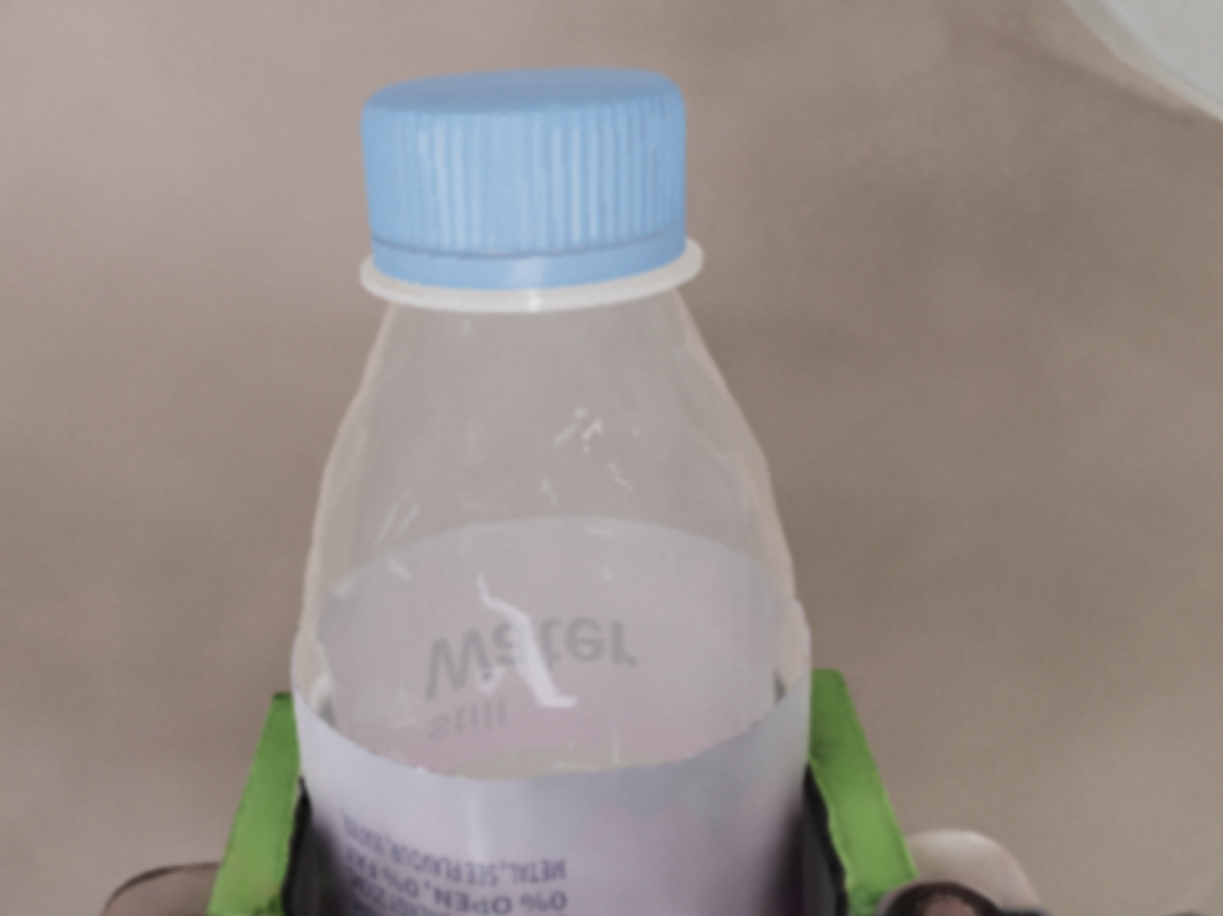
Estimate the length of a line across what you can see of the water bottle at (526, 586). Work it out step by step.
True size ~ 4.9 cm
Opposite edges: (304, 586), (794, 586)
Apparent size = 794 - 304 = 490 px
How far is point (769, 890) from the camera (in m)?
0.13
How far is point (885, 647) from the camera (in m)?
0.27
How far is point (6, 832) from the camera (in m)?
0.28
